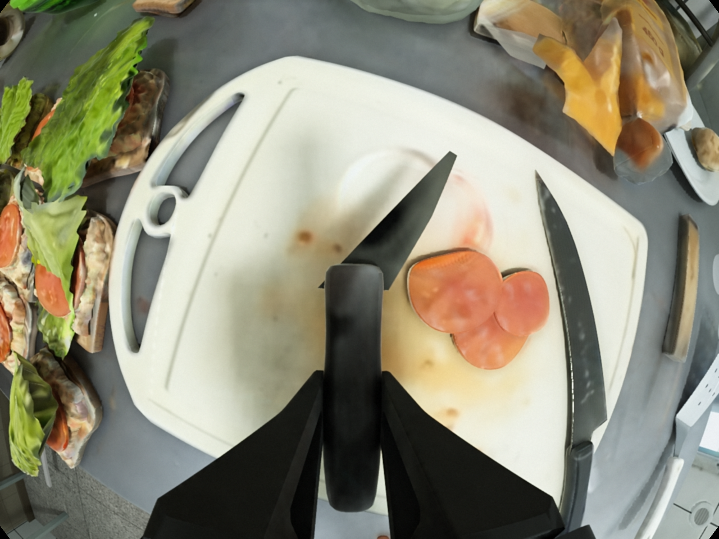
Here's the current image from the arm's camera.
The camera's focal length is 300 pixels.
depth check: the pale green lettuce at (49,223) vs the small black knife at (356,302), which is farther
Reply in plain English.
That's the pale green lettuce.
depth check: the long brown block at (676,343) vs the crumpled plastic food bag at (592,69), which is farther
Reply in plain English.
That's the long brown block.
depth check: the tomato slice at (48,288) vs the spot at (570,24), which is farther
Reply in plain English.
That's the spot at (570,24).
depth check: the spot at (538,395) vs the spot at (377,55), which is farther
Reply in plain English.
That's the spot at (377,55).
I want to know how far the black kitchen knife at (592,384) is from the camera. (in centimeters) No need to be exact. Reply in plain English.
Approximately 16 centimeters.
